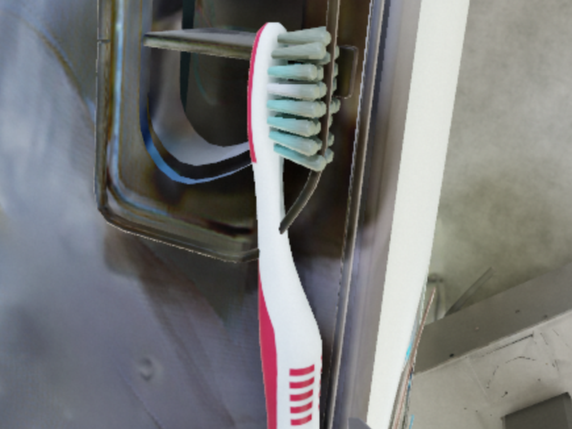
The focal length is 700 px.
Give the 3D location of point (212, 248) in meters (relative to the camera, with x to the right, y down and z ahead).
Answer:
(-0.016, 0.007, 0.158)

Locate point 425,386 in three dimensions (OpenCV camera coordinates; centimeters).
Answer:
(24.3, 28.7, 122.8)

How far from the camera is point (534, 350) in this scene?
1156mm

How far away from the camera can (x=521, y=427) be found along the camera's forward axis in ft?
3.769

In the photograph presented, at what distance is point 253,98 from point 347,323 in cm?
5.9

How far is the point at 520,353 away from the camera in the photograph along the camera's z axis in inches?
45.82

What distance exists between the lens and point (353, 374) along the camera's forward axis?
17.1 cm

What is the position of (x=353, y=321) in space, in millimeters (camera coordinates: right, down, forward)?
(16, 24, 167)

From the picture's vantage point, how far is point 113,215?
6.40 inches

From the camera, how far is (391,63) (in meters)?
0.147

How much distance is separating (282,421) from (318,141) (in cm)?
6.2

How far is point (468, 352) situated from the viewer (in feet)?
3.900

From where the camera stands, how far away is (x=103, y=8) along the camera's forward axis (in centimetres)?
14.6

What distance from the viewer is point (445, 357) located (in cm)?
121.9
